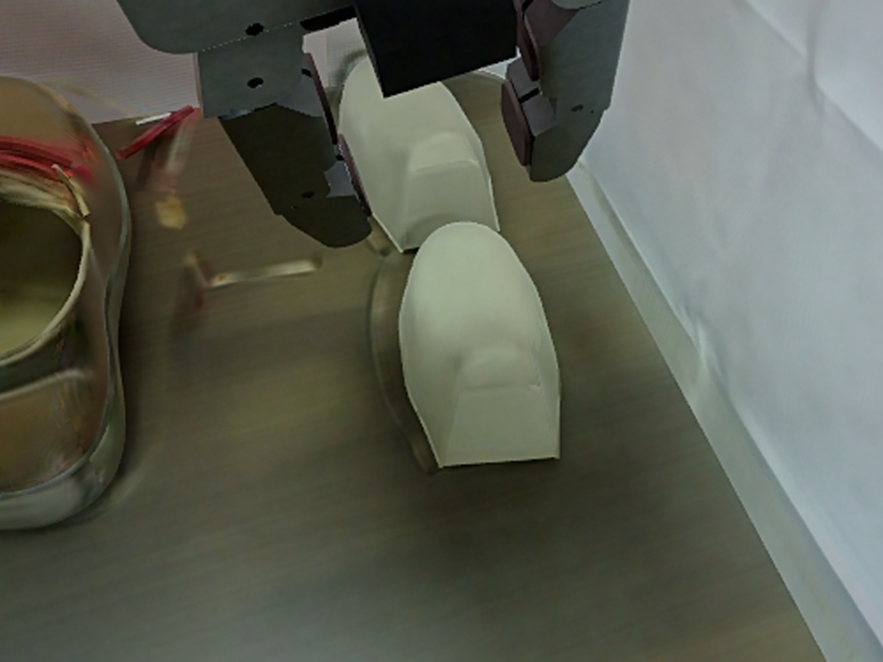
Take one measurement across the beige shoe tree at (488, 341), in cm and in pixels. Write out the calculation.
Real span ≈ 7.5 cm
Endpoints: (401, 352), (550, 335)
Apparent span = √((550 - 401)² + (352 - 335)²) = 150 px
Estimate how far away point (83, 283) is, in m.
0.479
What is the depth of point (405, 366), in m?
0.550
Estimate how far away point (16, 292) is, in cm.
53.1
